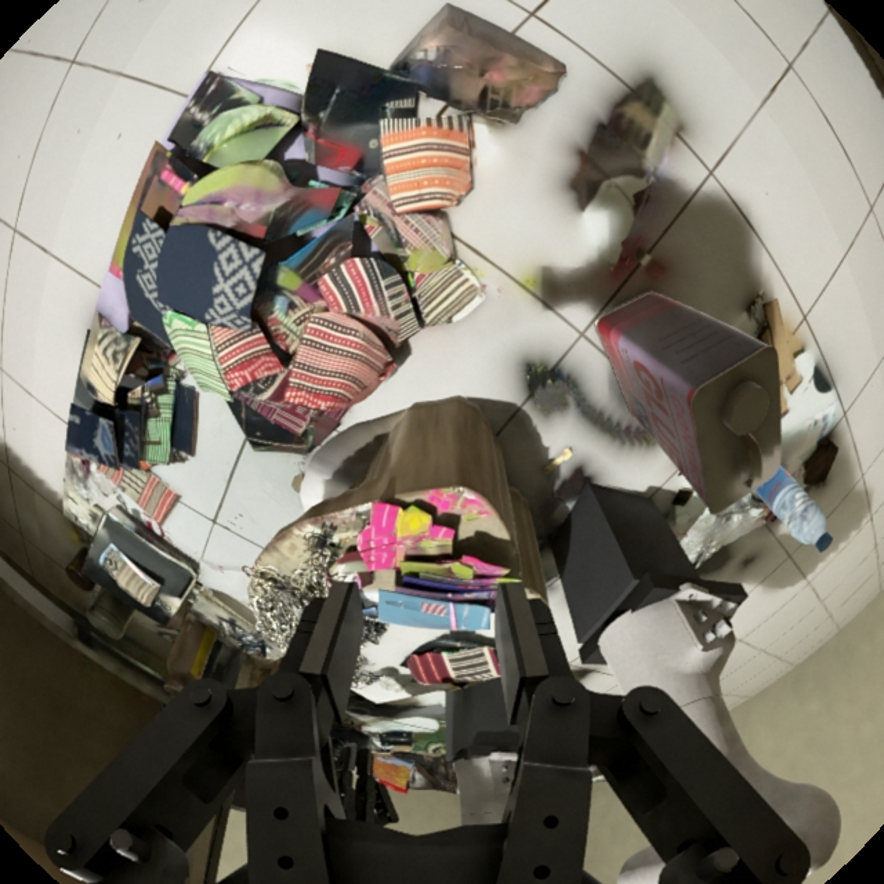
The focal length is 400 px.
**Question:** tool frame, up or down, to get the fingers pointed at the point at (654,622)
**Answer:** down

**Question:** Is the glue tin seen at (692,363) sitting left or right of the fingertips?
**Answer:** right

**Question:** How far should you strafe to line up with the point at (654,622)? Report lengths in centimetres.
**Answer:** right: 25.5 centimetres

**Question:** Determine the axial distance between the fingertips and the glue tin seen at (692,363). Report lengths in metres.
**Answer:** 0.217 metres

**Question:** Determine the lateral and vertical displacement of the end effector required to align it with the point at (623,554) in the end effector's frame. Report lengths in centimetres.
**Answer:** right: 23.6 centimetres, then down: 20.6 centimetres

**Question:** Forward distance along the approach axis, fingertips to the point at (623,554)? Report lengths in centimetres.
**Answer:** 30.5 centimetres

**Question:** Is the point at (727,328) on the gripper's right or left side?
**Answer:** right

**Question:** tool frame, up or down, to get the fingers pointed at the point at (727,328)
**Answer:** up

